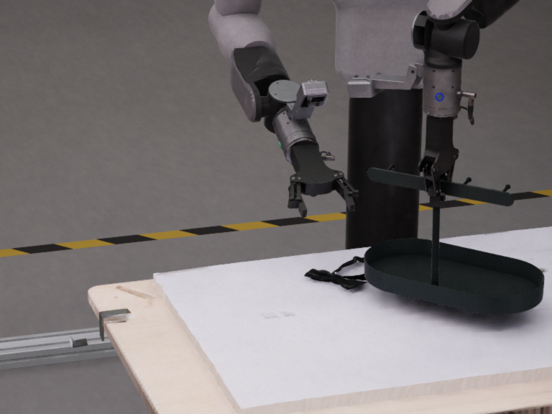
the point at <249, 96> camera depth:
3.51 m
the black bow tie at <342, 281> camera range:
3.44 m
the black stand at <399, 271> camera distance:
3.40 m
